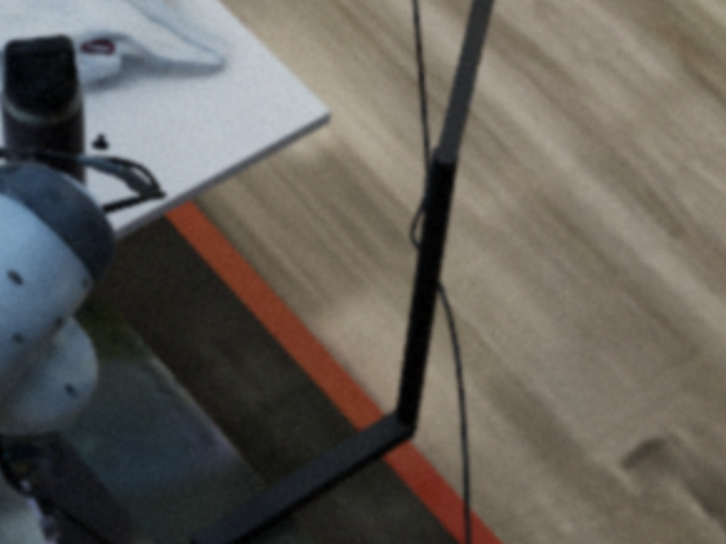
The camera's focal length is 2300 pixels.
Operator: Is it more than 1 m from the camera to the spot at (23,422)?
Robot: Yes
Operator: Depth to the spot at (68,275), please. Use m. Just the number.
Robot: 1.62
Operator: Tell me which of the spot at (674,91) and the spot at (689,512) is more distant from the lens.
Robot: spot at (674,91)
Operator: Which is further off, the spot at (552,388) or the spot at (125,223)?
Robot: spot at (552,388)
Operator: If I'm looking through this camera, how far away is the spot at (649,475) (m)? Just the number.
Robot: 3.27
